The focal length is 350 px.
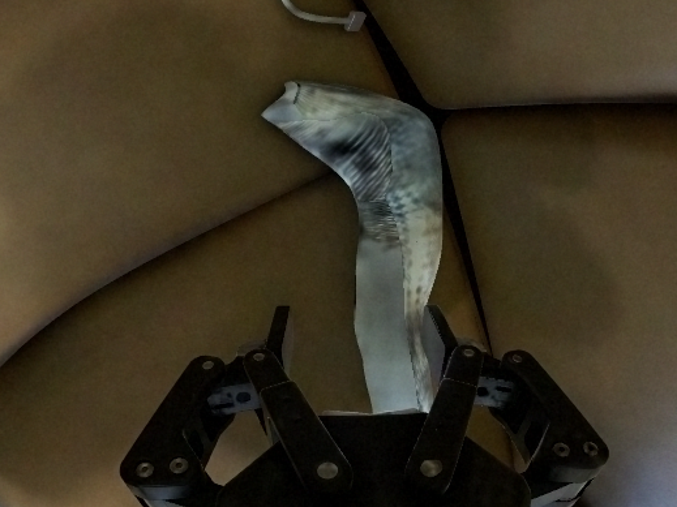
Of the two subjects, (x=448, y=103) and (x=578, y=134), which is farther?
(x=448, y=103)

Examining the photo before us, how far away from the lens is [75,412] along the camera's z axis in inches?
6.50

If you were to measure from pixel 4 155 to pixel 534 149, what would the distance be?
0.280 meters

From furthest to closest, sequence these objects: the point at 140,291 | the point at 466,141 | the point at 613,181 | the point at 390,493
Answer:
1. the point at 466,141
2. the point at 140,291
3. the point at 613,181
4. the point at 390,493

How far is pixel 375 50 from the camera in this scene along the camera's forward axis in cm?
22.3

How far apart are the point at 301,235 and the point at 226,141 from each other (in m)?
0.070

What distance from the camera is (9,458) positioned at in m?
0.148

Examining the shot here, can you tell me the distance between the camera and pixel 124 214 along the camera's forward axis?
0.555 ft

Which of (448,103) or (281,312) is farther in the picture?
(448,103)

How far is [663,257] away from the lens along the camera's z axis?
90mm

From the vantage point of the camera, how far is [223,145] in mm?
180

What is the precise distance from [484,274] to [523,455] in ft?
0.541

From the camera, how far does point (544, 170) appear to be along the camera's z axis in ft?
0.468

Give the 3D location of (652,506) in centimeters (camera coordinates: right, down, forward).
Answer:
(18.0, 13.9, 10.1)

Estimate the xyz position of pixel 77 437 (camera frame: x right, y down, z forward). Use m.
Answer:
(-0.176, 0.120, 0.164)

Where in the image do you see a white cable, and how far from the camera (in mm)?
(354,24), 188 mm

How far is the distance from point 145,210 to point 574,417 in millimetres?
216

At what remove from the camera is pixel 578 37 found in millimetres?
90
